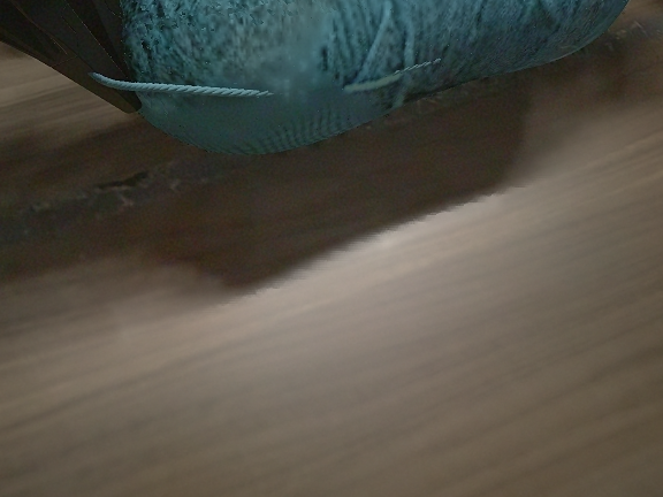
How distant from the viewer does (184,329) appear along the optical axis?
33.5 centimetres

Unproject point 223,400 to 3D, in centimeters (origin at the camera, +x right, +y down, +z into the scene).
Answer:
(-4.9, 7.0, 32.4)

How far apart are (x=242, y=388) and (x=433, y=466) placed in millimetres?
95

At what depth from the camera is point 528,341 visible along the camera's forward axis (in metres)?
0.367

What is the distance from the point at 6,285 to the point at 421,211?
0.215 m

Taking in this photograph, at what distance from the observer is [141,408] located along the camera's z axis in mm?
315

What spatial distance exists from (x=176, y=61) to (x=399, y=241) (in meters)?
0.159

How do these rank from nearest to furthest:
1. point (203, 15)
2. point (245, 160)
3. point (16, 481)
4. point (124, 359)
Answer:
1. point (203, 15)
2. point (16, 481)
3. point (124, 359)
4. point (245, 160)

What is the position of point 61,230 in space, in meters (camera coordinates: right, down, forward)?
(-0.133, -0.009, 0.346)

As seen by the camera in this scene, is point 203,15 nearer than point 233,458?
Yes

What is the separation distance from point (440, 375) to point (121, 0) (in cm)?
22.4

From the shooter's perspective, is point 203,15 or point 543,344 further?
point 543,344

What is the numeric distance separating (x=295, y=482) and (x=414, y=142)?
0.665ft

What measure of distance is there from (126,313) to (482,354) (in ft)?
0.580

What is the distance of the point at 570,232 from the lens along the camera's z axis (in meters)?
0.403

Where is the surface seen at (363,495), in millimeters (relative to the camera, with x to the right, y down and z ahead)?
(14, 110, 317)

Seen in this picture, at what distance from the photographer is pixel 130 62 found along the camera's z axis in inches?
11.33

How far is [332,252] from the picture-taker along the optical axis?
369 mm

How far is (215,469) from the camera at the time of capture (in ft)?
1.016

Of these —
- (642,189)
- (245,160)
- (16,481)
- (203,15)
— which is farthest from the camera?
(642,189)

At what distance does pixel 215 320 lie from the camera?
340 mm

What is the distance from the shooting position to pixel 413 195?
0.395 meters

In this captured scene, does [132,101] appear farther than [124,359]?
No
